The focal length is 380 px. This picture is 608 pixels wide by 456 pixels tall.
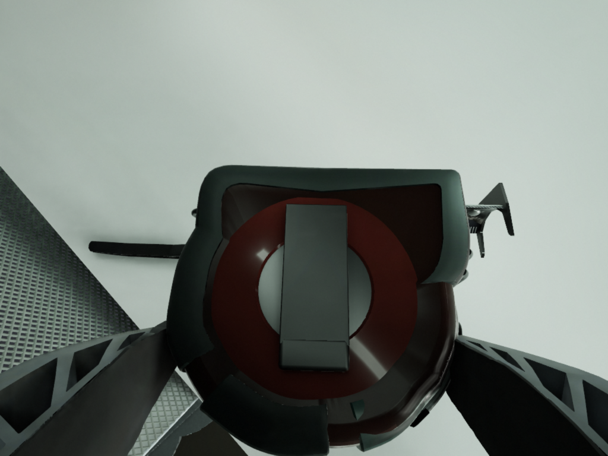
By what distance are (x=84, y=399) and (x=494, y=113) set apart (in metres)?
0.280

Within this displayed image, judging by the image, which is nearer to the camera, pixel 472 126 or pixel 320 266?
pixel 320 266

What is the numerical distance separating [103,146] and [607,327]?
36.0cm

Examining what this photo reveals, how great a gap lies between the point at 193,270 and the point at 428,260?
0.068 metres

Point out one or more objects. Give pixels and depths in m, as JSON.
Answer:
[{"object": "tape measure", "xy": [320, 312], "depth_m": 0.099}]

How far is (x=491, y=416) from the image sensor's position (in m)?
0.087

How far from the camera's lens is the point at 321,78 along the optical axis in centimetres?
26.5

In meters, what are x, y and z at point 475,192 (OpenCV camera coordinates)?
(0.116, -0.024, 0.255)

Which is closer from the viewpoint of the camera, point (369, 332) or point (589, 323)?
point (369, 332)

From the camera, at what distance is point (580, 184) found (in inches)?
10.00

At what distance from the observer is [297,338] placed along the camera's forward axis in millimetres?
96

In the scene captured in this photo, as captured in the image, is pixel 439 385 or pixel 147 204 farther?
pixel 147 204

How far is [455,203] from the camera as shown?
4.52 inches

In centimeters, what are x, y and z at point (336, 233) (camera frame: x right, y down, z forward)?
(0.9, 0.1, 10.7)

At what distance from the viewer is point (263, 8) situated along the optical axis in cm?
27.0

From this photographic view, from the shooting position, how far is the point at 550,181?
0.835 feet

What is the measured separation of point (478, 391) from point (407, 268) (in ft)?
0.115

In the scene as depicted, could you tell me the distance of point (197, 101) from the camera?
0.869 ft
